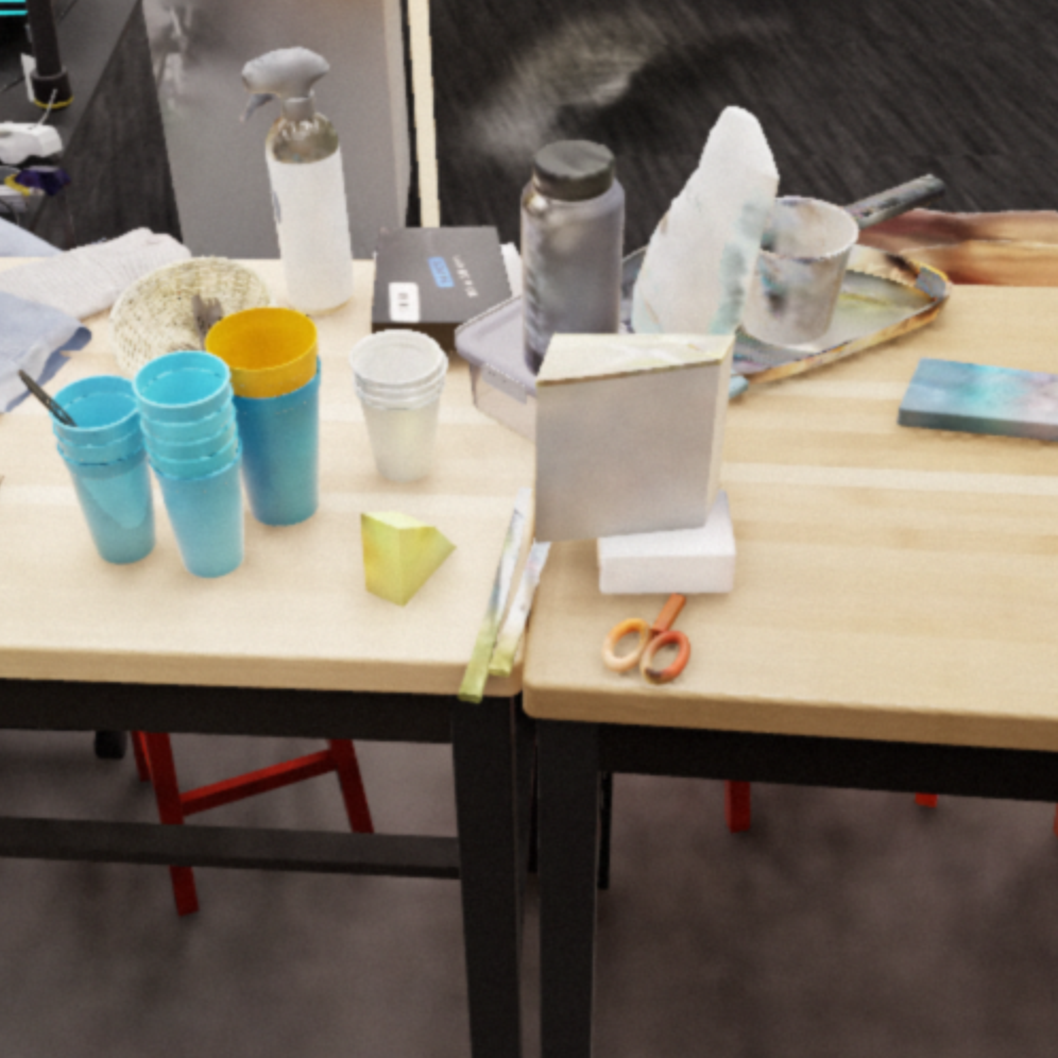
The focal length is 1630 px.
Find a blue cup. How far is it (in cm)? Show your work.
Location: (171, 394)
Edge pixels: (132, 386), (229, 386)
Apparent size = 229 - 132 = 97 px
Physical size ≈ 7.8 cm
Distance from the camera = focal length × physical size / apparent size = 1630 × 7.8 / 97 = 131.1 cm
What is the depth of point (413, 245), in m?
1.658
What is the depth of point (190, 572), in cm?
137.2
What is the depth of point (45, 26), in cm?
218.6
